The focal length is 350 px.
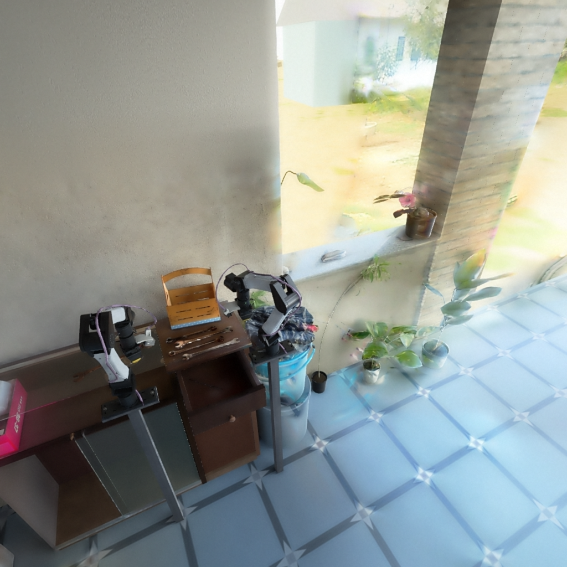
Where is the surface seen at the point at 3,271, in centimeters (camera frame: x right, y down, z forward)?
(-114.6, -4.9, 141.7)

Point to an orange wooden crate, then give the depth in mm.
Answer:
(190,290), 1803 mm

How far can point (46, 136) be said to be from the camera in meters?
1.26

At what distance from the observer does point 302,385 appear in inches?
80.88

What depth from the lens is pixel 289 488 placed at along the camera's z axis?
2.09m

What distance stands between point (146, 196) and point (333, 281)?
4.118 ft

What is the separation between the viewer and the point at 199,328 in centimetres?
174.3

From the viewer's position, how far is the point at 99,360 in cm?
117.9

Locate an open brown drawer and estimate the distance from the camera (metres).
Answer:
[235, 402], 1.434 metres

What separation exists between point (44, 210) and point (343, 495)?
2124 mm

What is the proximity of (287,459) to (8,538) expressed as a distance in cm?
159.2

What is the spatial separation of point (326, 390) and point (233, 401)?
1.40 m

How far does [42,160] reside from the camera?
1286 mm

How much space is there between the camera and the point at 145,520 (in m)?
1.96

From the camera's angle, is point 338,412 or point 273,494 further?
point 338,412

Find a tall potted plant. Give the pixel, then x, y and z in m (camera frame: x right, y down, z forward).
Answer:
(317, 386), at (0.255, 0.774, 2.599)

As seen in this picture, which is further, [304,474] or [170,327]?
[304,474]

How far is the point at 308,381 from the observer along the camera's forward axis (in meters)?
2.20

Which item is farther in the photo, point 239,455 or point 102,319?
point 239,455

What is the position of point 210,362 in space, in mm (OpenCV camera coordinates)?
(-366, 396, 1741)
